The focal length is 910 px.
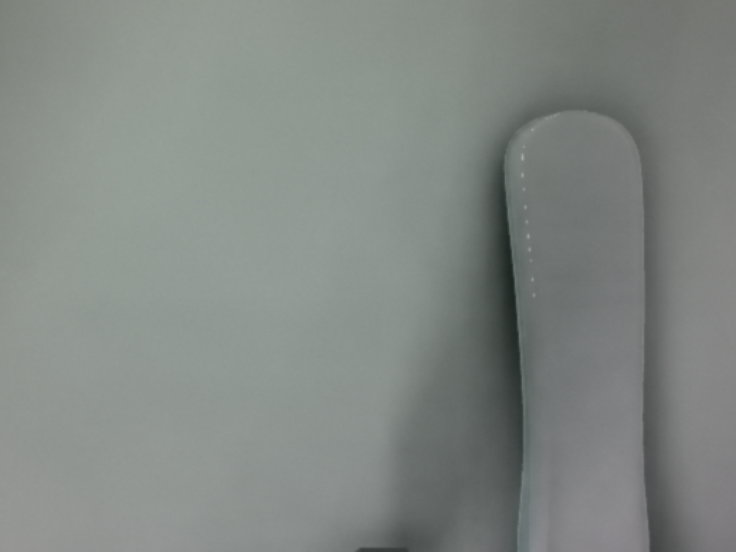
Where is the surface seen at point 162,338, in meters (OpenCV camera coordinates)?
(-0.027, 0.008, 0.120)

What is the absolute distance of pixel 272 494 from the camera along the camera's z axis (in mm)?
125

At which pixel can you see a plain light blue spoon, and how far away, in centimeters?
(589, 371), 11.6 centimeters

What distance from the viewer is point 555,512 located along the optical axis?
4.64 inches

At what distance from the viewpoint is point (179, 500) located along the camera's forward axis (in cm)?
12.4

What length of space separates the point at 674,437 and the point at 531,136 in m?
0.047

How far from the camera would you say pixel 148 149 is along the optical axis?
11.6 cm

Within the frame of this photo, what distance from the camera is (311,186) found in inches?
4.67

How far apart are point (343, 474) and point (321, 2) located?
6.3 cm

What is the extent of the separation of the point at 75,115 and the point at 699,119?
0.265ft

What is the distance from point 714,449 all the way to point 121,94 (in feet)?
0.304

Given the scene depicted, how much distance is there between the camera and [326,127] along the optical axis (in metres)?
0.118

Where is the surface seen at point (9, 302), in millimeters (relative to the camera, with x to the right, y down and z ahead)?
(-48, 4, 117)

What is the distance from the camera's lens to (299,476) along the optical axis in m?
0.125

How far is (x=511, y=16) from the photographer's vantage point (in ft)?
0.386
